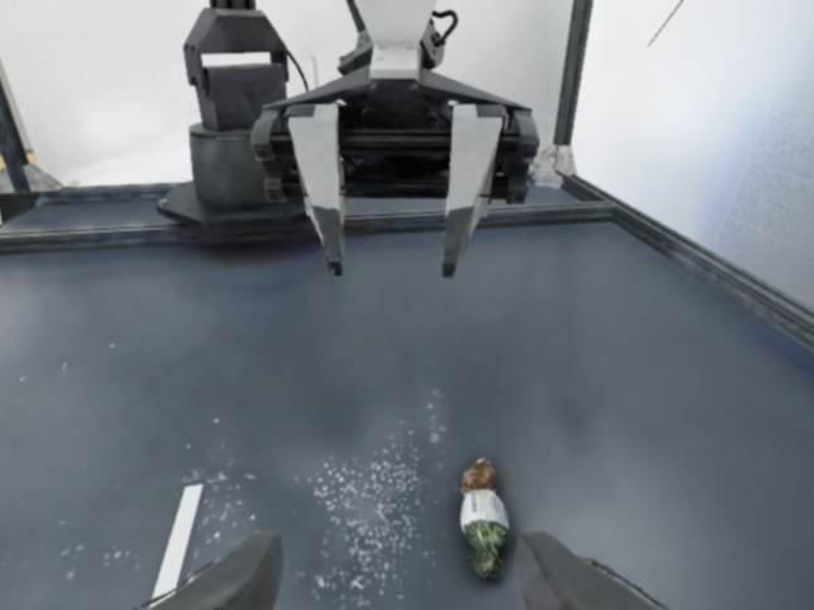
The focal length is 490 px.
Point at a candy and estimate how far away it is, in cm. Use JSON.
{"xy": [477, 534], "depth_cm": 21.8}
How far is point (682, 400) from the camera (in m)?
0.311
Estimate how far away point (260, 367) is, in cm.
34.6
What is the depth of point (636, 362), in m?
0.346
